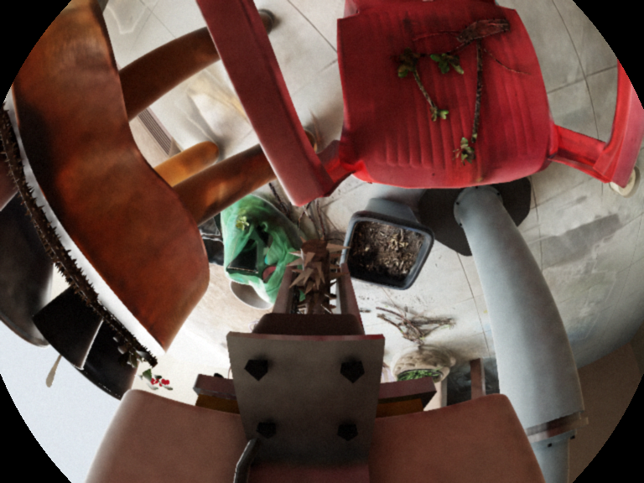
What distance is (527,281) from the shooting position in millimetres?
388

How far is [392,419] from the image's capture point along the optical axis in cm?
5.1

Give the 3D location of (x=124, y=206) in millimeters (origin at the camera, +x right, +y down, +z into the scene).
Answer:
(-212, -37, 195)

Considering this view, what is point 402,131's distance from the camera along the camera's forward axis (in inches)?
15.54

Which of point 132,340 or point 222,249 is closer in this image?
point 132,340

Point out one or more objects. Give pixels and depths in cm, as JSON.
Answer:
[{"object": "thorny branch", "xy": [318, 293], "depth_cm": 12.9}, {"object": "leafy cuttings", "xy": [437, 57], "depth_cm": 29.2}]

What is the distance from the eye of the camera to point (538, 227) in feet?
2.534

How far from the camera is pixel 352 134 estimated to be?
41.6 centimetres

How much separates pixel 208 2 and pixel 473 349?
2.069m

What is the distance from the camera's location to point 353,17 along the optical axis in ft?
0.947

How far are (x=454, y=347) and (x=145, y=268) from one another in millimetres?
1837

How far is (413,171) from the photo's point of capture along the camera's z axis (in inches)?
16.44

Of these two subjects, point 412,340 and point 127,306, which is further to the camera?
point 412,340

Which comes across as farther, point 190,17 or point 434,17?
point 190,17

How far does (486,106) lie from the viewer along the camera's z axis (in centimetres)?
31.9

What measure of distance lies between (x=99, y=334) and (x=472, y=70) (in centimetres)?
93.0

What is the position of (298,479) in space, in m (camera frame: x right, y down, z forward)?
(-0.005, 0.053, 0.034)

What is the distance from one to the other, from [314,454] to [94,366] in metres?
0.589
